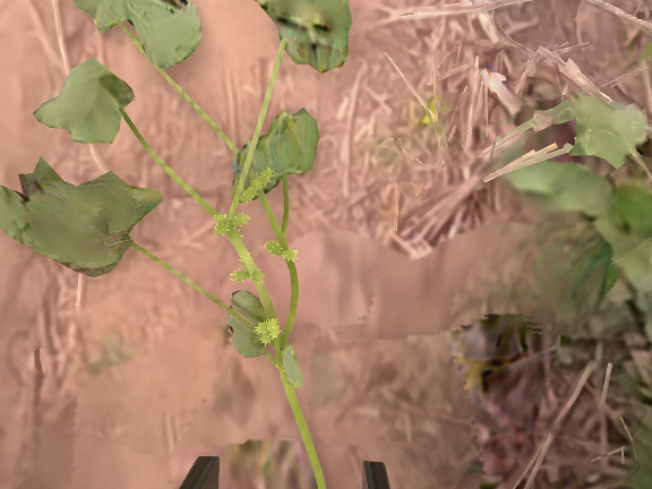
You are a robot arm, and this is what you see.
I want to know how far the surface at (x=93, y=238) is from the surface at (x=238, y=237). Tell me briefly.

Roughly 11.0 cm.

What depth does the camera see the fallen green leaf seen at (x=614, y=142) at? Tell me briefly.

34.6 cm.

Is the camera more than 13 cm away from the green plant sprig seen at (x=280, y=250)?

Yes

distance from the fallen green leaf seen at (x=614, y=142) to the green branch seen at (x=255, y=319)? Tell me briefly.

roughly 30.8 cm

Please tell me the depth of the green branch seen at (x=255, y=319) as seen from the camera. Tell me briefly.

Roughly 33.9 cm from the viewpoint.

How distant is the surface at (x=574, y=108) from the green plant sprig seen at (x=280, y=250)? Tell me briefly.

The distance is about 24.8 cm.

From where this photo was taken, how far away is the surface at (x=335, y=53)? Tell me briefly.

Close to 29.3 cm.

